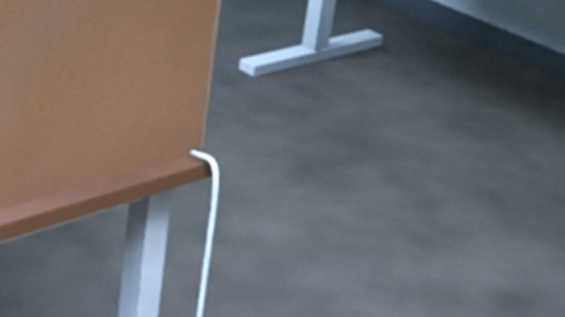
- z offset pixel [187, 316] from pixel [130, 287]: 0.88 m
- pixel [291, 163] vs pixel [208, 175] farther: pixel [291, 163]
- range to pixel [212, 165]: 1.76 m
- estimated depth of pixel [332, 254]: 3.09 m
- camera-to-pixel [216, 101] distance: 3.85 m
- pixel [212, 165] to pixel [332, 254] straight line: 1.37 m
